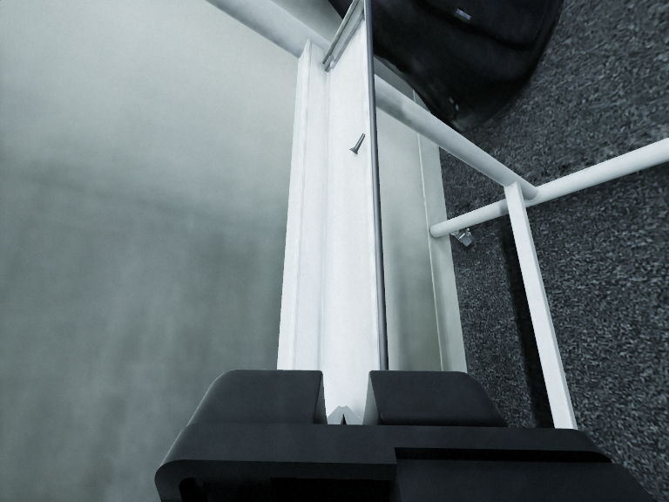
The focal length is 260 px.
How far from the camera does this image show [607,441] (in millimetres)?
502

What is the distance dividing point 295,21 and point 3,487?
1.934 feet

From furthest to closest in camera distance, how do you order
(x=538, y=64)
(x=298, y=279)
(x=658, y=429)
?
(x=538, y=64) > (x=658, y=429) > (x=298, y=279)

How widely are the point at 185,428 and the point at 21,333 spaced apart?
1.504 feet

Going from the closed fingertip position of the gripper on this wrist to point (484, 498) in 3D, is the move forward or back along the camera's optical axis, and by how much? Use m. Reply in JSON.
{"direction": "back", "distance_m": 0.112}

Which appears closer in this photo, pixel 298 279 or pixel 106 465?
pixel 298 279

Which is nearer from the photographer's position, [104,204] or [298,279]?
[298,279]

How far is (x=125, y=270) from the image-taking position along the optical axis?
1.254 feet

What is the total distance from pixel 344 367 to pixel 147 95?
0.570 meters

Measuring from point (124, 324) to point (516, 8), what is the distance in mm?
1056

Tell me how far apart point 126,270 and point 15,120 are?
24.9cm

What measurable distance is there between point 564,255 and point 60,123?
99.5 centimetres

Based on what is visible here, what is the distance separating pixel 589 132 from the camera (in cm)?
60.8

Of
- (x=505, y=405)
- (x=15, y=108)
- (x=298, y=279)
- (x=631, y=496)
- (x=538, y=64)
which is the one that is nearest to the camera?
(x=631, y=496)

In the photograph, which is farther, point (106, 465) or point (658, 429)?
point (658, 429)

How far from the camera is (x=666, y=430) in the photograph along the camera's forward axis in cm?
44.7

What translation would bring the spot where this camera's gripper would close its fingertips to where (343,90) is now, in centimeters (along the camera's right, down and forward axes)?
(0.4, -23.9, 9.7)

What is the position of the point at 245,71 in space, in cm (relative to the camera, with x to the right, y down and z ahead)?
(-20.4, -41.1, 58.8)

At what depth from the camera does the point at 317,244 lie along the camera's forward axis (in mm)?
218

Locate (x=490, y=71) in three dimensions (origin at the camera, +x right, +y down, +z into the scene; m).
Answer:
(0.410, -0.470, 0.676)

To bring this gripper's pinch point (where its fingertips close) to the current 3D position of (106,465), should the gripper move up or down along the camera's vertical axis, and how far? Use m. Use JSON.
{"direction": "down", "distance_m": 0.181}

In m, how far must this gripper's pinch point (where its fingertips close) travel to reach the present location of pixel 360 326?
0.048

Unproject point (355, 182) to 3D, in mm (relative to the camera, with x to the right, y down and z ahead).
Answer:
(16, -51, 194)

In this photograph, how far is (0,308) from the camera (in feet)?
1.013

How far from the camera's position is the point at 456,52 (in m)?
0.649

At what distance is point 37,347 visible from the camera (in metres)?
0.317

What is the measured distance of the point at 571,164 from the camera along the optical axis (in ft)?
2.051
